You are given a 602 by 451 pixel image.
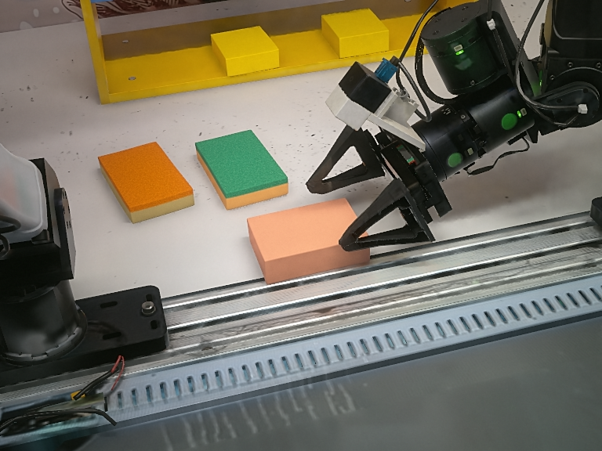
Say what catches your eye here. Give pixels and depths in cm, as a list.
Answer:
- orange cleaning sponge (133, 184): 86.6 cm
- green cleaning sponge (241, 167): 88.2 cm
- peach cleaning sponge (277, 234): 76.7 cm
- bright yellow cleaning sponge (363, 40): 109.7 cm

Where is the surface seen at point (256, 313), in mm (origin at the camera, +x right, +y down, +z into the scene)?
(-39, 77, 731)

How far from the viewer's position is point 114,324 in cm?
68.1

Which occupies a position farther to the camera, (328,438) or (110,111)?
(110,111)

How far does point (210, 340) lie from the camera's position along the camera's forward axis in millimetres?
693

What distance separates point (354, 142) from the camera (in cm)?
79.7

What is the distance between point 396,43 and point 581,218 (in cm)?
42.6

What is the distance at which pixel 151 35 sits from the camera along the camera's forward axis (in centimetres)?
119.8

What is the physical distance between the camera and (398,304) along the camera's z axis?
72.7cm

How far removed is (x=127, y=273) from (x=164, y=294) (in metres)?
0.050

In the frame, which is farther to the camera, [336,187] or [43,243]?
[336,187]

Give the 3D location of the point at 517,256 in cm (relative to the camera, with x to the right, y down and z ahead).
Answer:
(19.9, 2.8, 76.9)

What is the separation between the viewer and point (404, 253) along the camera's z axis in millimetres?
783

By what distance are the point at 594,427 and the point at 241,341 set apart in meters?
0.284

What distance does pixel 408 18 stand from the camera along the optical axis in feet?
3.942

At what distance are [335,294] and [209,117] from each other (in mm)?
368

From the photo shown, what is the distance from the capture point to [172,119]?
1.020 meters

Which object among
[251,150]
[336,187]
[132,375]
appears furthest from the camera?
[251,150]
